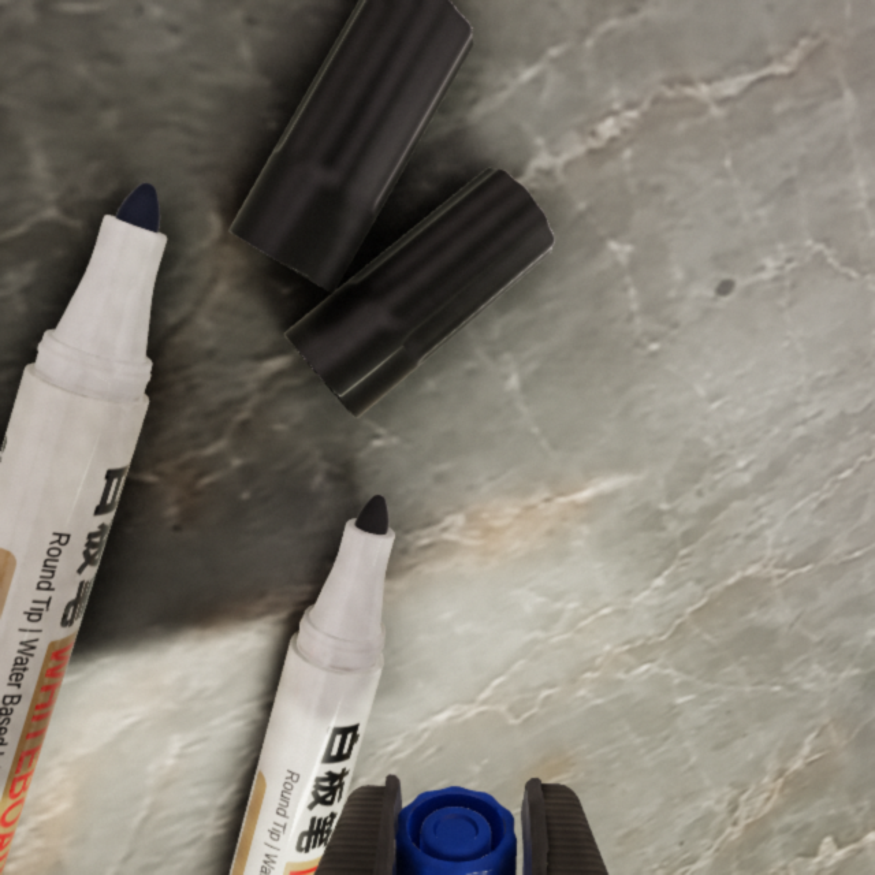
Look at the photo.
1. The black pen cap at x=394, y=319 — how much sideways and how much up or down to line up? [millimetres]
8 millimeters to the left; 52 millimeters up.
2. Along the approach direction, how far is the black pen cap at x=394, y=319 past the fingertips? [millimetres]
31 millimeters.
3. Is the closest approach of the TCP's axis to the white pen at x=343, y=645 within 43 millimeters? Answer yes or no.
Yes.
4. How much more must the gripper move forward for its fingers to be level with the white pen at x=343, y=645? [millimetres]
21 millimeters.
